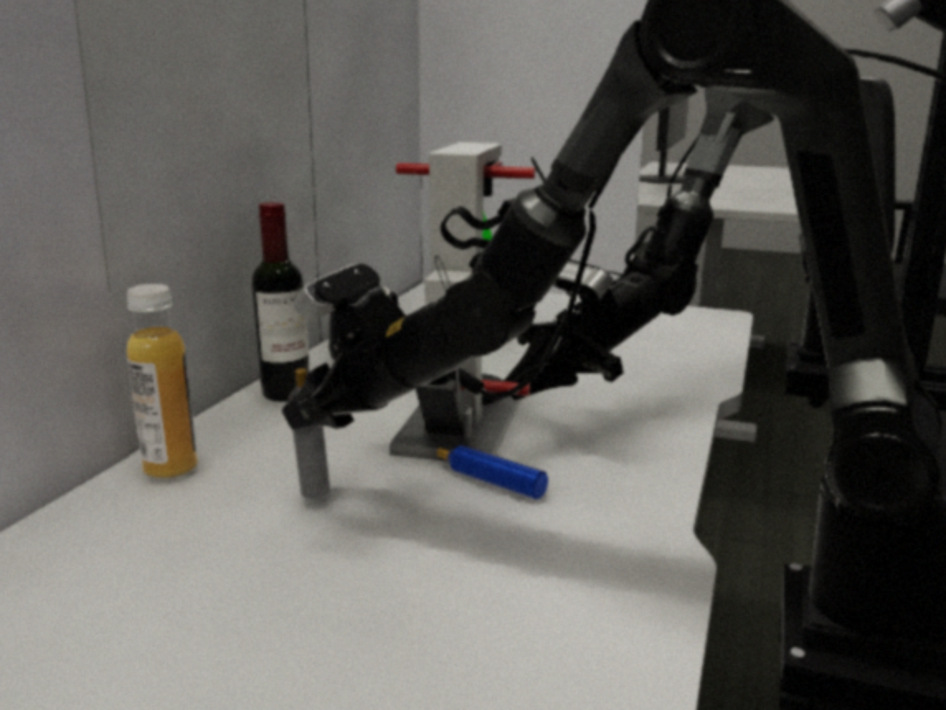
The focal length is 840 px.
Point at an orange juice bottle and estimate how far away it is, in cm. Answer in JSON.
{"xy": [164, 405], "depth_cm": 80.7}
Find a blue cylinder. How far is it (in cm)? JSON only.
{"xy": [522, 481], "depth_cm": 79.6}
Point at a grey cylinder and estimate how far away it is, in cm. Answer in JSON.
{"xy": [312, 466], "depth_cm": 77.2}
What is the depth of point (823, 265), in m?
0.51
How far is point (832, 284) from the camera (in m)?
0.51
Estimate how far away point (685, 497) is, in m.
0.81
